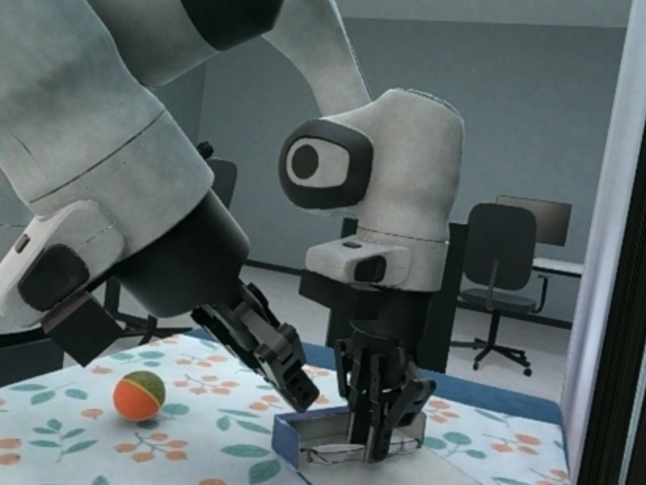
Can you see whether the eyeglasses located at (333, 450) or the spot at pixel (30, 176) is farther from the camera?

eyeglasses located at (333, 450)

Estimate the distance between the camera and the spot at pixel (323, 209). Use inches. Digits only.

20.5

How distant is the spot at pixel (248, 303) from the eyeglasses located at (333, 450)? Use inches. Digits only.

9.7

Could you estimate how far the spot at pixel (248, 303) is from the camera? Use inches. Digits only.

12.6

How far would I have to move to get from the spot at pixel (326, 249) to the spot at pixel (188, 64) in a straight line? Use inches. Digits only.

7.8

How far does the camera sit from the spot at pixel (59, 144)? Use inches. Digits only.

10.3

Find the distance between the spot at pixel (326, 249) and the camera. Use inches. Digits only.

19.0

